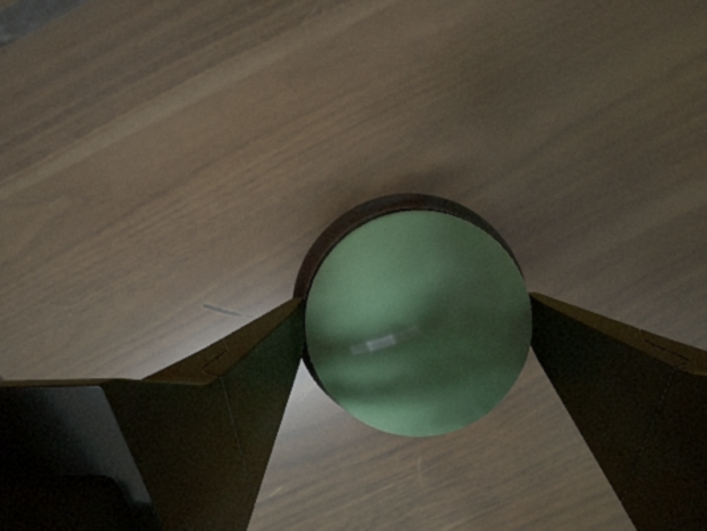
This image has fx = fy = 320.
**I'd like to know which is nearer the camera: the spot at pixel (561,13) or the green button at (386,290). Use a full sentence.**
Of the spot at pixel (561,13) and the green button at (386,290), the camera is closer to the green button at (386,290).

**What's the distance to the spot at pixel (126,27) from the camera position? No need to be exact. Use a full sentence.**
The image puts the spot at pixel (126,27) at a depth of 19 centimeters.

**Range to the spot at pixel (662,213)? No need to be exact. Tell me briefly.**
The depth of the spot at pixel (662,213) is 17 centimeters.

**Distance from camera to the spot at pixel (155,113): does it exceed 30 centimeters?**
Nope.

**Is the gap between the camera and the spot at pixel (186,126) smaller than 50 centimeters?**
Yep.

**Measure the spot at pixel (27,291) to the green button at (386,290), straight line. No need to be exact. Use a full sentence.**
Taking depth into account, the spot at pixel (27,291) and the green button at (386,290) are 22 centimeters apart.

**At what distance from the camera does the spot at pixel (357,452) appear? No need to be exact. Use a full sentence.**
From the lens, the spot at pixel (357,452) is about 19 centimeters away.

